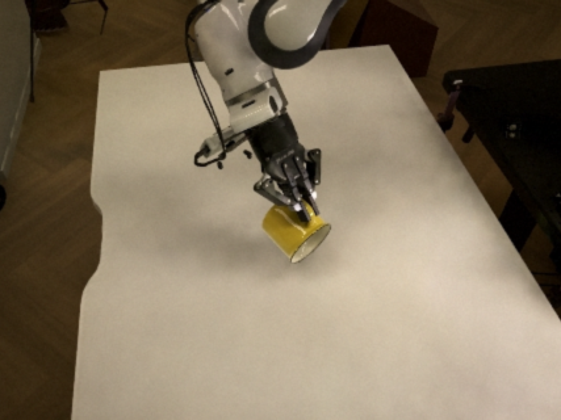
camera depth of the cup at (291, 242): 35.2 inches
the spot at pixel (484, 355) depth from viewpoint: 34.4 inches
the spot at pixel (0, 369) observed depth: 62.9 inches
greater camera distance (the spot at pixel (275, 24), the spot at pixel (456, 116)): the spot at pixel (456, 116)
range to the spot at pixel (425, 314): 36.4 inches
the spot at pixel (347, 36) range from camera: 97.1 inches
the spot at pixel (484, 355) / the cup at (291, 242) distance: 14.1 inches
